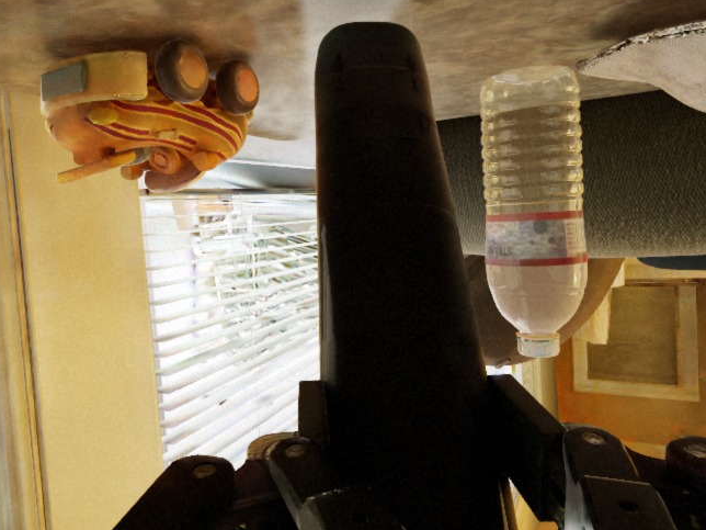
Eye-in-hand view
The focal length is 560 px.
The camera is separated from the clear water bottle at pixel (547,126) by 358 mm.
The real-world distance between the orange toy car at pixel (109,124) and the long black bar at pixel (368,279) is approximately 160 mm.
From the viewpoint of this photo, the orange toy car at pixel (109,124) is 248 mm away.
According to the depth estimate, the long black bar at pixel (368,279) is 168 mm from the camera.
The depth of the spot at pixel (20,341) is 421 mm.
